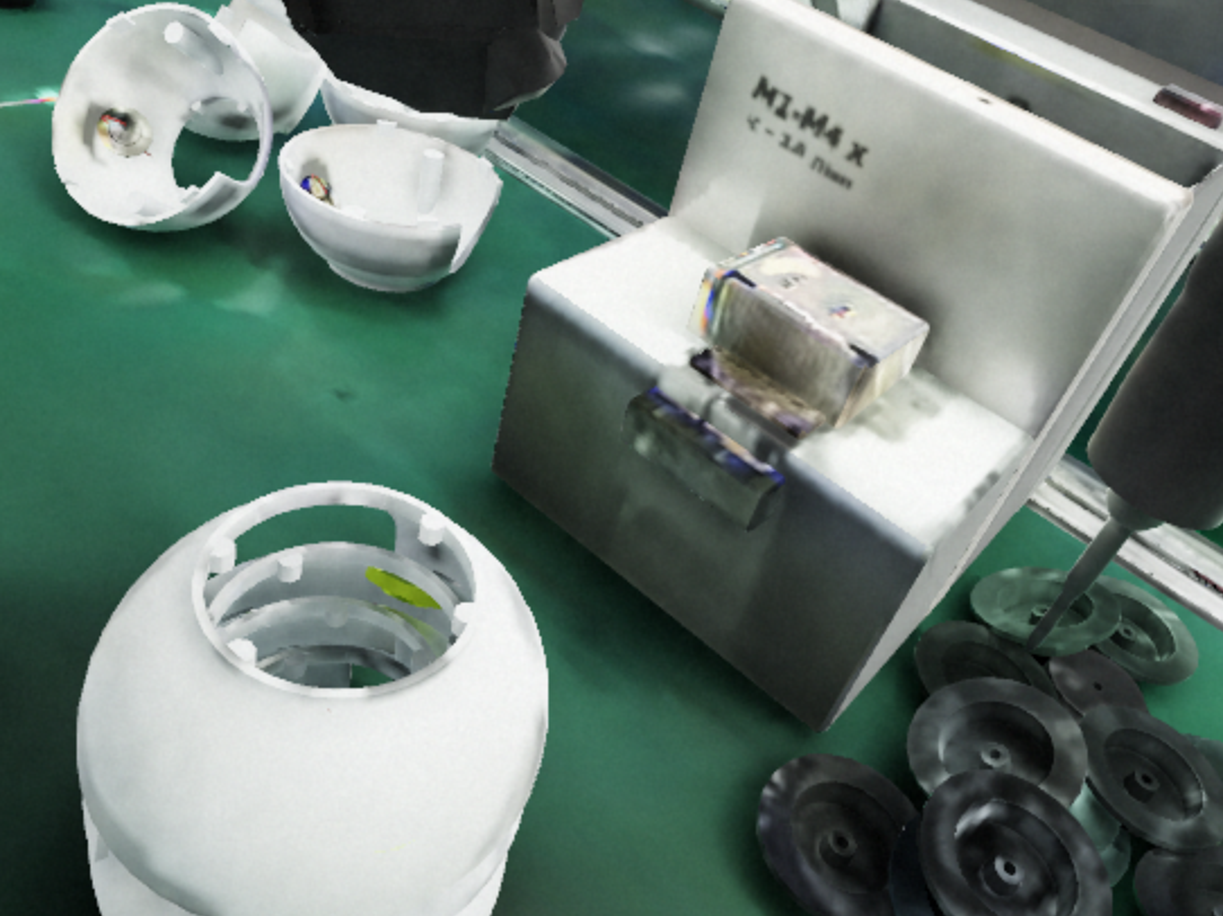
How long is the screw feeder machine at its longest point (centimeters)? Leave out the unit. 20.2
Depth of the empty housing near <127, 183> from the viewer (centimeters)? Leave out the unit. 36.1
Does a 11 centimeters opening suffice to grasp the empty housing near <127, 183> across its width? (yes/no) Yes
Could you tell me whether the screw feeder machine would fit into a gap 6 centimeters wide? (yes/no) No
